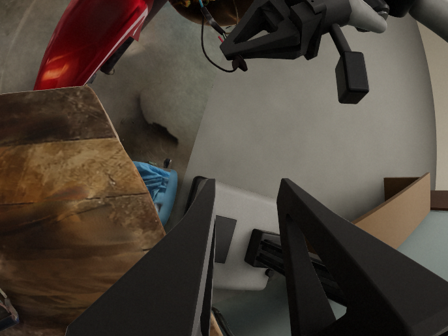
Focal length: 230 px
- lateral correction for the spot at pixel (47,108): left
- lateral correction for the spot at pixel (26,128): left
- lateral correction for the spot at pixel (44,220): left
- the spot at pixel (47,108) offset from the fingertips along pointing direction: 6.0 centimeters
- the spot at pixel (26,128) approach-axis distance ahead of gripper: 4.6 centimeters
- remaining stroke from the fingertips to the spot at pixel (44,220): 0.8 centimeters
